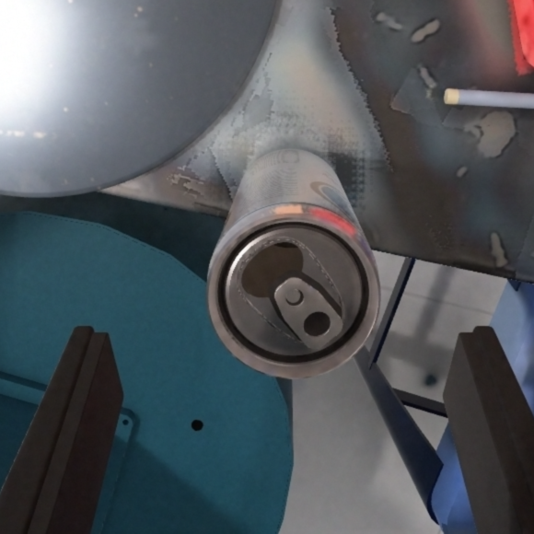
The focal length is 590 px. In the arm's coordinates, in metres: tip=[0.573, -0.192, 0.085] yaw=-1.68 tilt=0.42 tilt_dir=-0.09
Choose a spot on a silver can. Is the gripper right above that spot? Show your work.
Silver can: at (317, 248)
Where the gripper would land: (284, 286)
Error right in the image ≈ 0.010 m
Error up in the image ≈ 0.011 m
Image right, in the arm's axes = (cos(yaw), sin(yaw)) = (cos(-1.68), sin(-1.68)) = (-0.109, -0.994)
Image up, in the arm's axes = (-sin(yaw), cos(yaw)) = (0.994, -0.109)
Move = error right × image right + error up × image up = 0.010 × (-0.109, -0.994) + 0.011 × (0.994, -0.109) = (0.010, -0.011) m
New position = tip + move = (0.573, -0.192) + (0.010, -0.011) = (0.583, -0.203) m
Length of the move = √(0.010² + (-0.011)²) = 0.015 m
Lined up (within 0.02 m)? 0.015 < 0.02, so yes
